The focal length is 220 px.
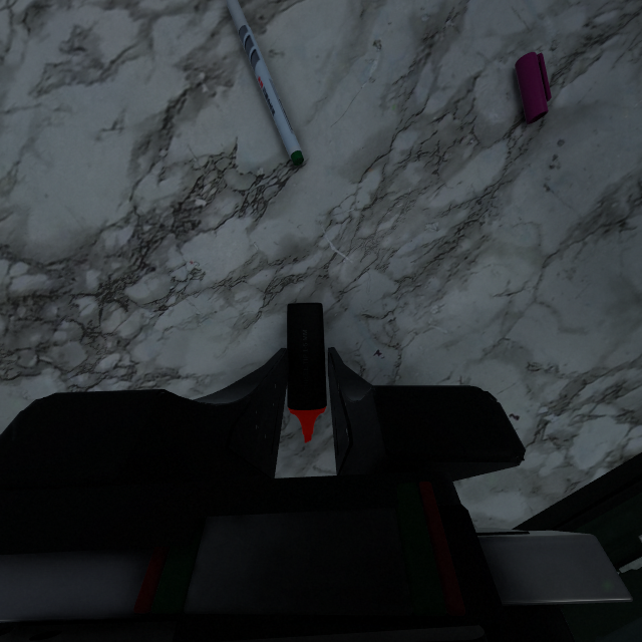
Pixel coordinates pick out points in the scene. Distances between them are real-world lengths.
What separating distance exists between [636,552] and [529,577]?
0.379 meters

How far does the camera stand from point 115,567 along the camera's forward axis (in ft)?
0.085

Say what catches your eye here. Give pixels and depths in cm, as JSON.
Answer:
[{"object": "black marker", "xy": [309, 400], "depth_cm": 14.3}, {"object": "purple pen cap", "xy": [531, 78], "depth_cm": 16.1}, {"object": "white pen", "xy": [269, 90], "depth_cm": 16.1}]

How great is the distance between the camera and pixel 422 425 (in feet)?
0.101

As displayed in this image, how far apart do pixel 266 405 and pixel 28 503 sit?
6.8 cm

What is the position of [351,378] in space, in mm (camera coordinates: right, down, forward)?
(13, 24, 90)

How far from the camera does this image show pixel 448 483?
1.00 inches

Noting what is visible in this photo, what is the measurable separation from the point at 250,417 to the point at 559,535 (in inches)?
2.65

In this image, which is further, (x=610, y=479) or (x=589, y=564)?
(x=610, y=479)

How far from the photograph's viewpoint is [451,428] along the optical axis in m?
0.030

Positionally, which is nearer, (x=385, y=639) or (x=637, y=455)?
(x=385, y=639)

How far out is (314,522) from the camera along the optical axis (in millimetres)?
23

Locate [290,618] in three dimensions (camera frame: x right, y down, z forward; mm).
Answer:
(-3, 26, 19)

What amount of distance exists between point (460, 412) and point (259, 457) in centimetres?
7.5

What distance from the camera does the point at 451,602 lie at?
19 mm

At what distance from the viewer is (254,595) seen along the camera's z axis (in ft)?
0.064

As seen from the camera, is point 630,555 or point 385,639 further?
point 630,555

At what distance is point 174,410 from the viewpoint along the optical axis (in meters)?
0.035
